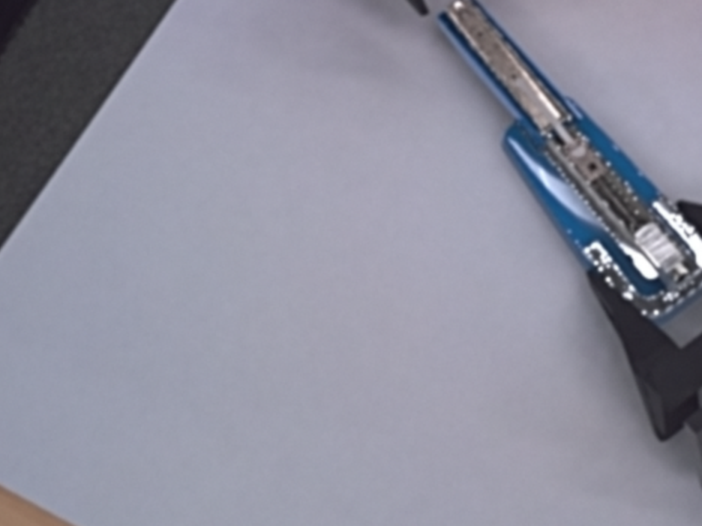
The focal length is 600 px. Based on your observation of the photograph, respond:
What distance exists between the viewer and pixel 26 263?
0.40 metres

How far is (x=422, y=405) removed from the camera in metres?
0.32

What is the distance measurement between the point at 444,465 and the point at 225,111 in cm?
24.3

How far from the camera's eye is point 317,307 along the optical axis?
344 millimetres

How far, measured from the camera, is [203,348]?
0.35m

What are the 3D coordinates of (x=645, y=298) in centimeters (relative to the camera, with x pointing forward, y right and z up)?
(27.9, 14.4, -1.9)

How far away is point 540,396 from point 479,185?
4.59 inches

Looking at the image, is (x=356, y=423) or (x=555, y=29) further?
(x=555, y=29)

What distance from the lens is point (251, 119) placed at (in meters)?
0.39

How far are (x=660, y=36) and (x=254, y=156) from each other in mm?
262

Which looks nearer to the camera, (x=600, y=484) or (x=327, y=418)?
(x=600, y=484)

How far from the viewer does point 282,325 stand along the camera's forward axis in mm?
346

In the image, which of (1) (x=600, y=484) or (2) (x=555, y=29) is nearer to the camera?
(1) (x=600, y=484)

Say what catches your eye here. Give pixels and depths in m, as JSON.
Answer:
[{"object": "blue stapler", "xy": [602, 197], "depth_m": 0.290}]

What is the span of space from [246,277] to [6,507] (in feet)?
0.52

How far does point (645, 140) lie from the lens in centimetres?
31.3

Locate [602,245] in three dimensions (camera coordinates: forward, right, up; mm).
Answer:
(295, 130, 8)

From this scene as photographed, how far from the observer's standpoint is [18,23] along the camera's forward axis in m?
1.38
